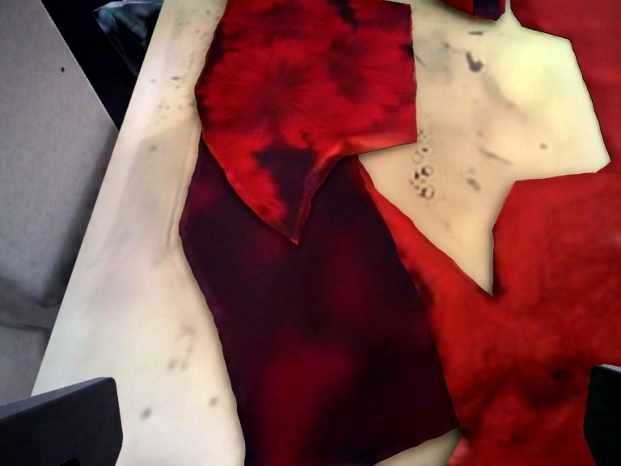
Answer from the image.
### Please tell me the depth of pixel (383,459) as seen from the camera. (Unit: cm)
34.3 centimeters.

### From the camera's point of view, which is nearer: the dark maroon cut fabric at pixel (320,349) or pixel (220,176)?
The dark maroon cut fabric at pixel (320,349).

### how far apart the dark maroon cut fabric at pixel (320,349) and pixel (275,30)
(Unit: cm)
33.3 centimeters.

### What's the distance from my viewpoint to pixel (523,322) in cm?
37.0 centimeters.

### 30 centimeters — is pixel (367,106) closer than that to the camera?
No.

